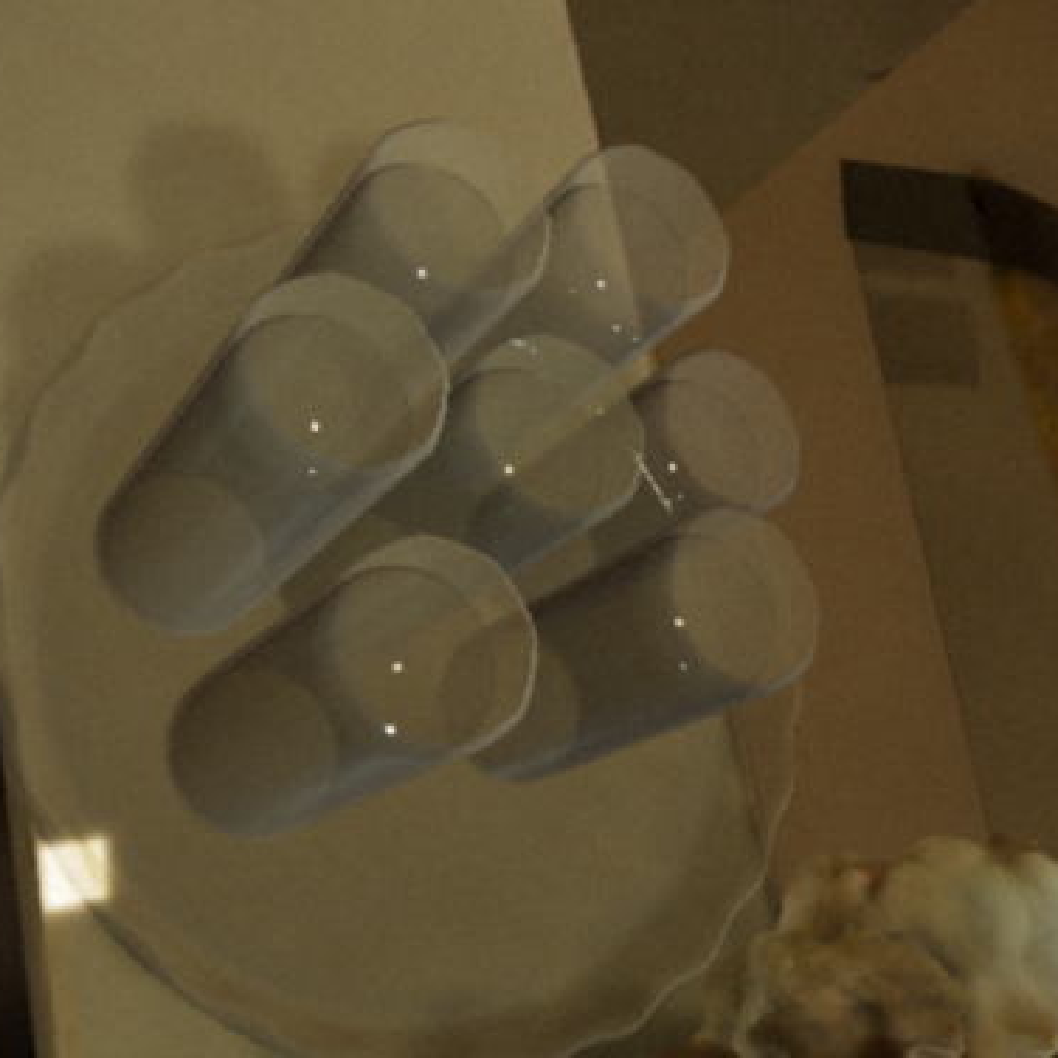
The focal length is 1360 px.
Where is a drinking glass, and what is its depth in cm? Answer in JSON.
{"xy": [685, 623], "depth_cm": 40.8}
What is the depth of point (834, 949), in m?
0.334
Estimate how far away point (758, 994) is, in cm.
42.3
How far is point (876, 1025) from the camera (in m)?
0.316
